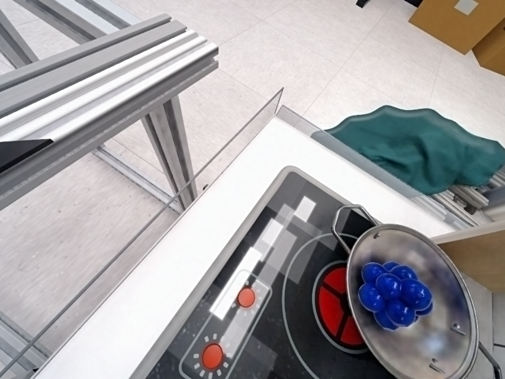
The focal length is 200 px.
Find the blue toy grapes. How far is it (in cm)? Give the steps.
Position in the image: (391, 297)
Endpoints: (370, 310), (416, 274)
Size in pixels = sqrt((416 - 370)^2 + (310 - 274)^2) = 58 px
Actual size: about 4.1 cm
Distance from the camera = focal length * actual size / size in pixels = 200 * 4.1 / 58 = 14.1 cm
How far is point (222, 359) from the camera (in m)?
0.124
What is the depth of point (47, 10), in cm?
22.0
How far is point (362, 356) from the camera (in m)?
0.141
